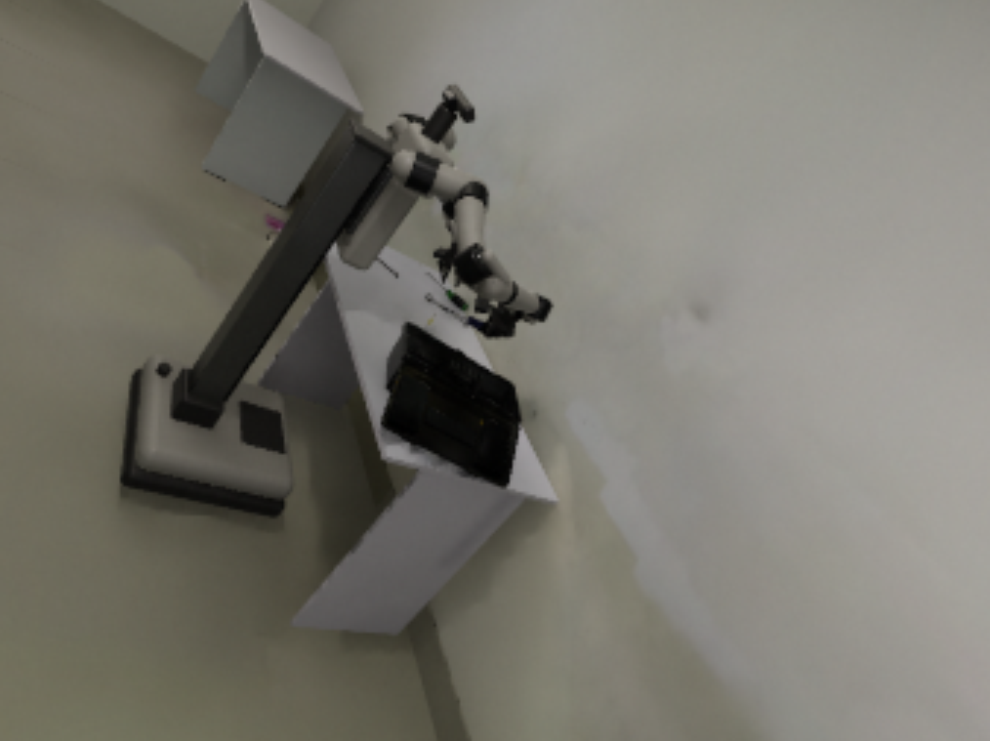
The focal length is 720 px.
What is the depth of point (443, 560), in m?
2.189
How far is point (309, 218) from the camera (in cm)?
193.1
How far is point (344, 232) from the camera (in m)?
2.043
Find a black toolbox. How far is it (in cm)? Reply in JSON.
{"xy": [464, 437], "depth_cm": 192.2}
